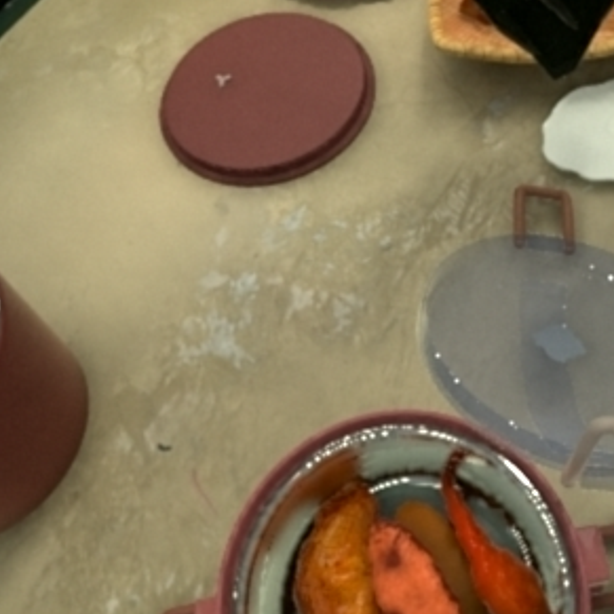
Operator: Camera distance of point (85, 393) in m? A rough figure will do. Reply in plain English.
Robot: It's roughly 0.43 metres from the lens.
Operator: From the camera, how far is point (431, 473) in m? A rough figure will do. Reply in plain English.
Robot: I'd estimate 0.36 metres.
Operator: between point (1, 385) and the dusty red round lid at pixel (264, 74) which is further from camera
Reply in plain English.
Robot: The dusty red round lid at pixel (264, 74) is deeper.
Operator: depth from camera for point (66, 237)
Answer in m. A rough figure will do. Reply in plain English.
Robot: About 0.49 metres.
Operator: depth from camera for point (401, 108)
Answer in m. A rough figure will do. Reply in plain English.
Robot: It's 0.47 metres away.
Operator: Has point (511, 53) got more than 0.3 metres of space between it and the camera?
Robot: yes
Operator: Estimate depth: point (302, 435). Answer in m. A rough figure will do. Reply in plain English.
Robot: It's roughly 0.39 metres from the lens.
